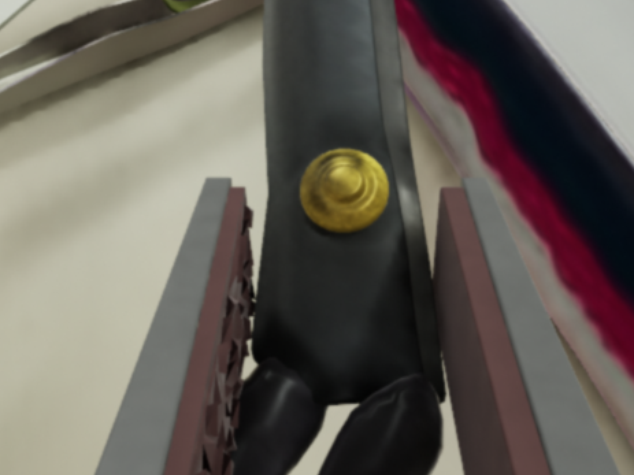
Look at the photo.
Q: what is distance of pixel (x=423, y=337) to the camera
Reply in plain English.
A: Its depth is about 4.1 inches.
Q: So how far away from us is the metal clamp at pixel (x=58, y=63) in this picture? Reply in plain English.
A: The camera is 10.2 inches from the metal clamp at pixel (x=58, y=63).
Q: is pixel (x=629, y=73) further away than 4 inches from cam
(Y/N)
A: Y
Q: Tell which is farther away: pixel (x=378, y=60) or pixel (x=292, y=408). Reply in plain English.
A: Pixel (x=378, y=60) is the farther one.
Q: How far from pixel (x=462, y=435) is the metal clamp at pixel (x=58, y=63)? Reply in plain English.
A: That's roughly 8.6 inches.
